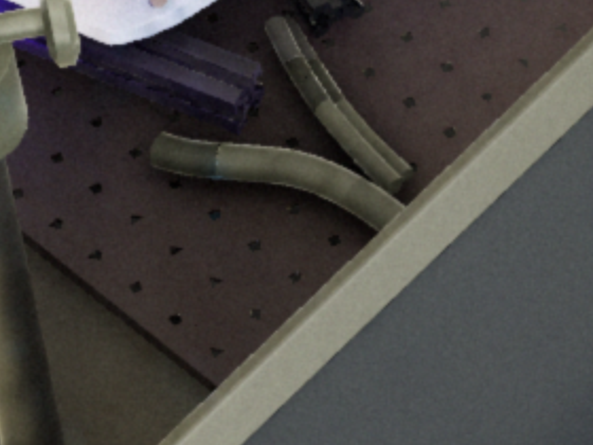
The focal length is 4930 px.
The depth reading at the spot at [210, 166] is 2.18 metres.
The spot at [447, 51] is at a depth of 2.22 metres.
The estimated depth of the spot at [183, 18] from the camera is 2.19 metres.
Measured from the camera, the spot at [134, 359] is 2.15 metres away.
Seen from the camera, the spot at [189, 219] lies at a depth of 2.18 metres.
